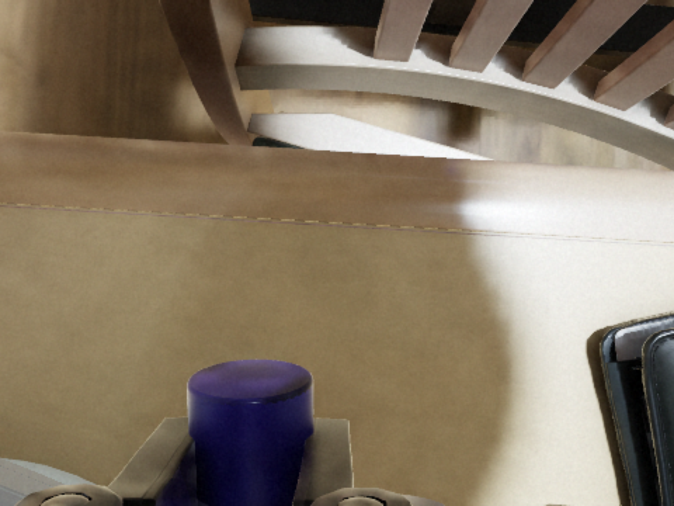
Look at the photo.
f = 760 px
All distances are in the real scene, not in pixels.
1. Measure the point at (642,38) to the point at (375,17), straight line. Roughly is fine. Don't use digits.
thirteen inches
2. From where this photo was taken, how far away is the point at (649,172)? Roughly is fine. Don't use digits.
ten inches
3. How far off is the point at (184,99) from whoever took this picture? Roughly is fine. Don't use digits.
forty inches
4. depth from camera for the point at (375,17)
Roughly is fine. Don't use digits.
thirty-six inches
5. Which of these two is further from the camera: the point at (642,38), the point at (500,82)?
the point at (642,38)
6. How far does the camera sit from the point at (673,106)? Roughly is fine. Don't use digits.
eighteen inches
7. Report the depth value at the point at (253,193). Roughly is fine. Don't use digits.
ten inches
